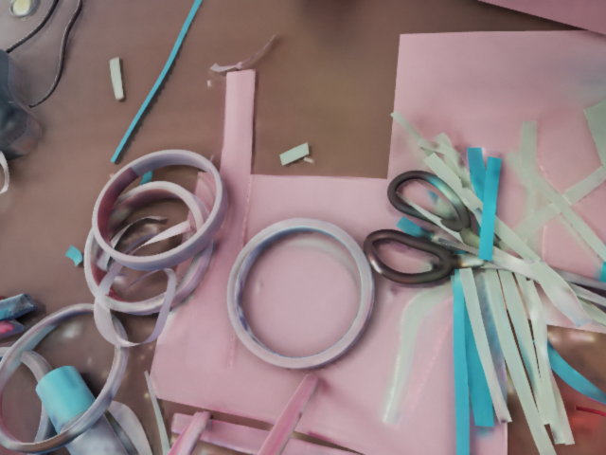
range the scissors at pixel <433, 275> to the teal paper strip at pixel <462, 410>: 70mm
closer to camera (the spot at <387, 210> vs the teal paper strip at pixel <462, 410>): The teal paper strip at pixel <462, 410>
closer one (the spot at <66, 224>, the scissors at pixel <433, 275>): The scissors at pixel <433, 275>
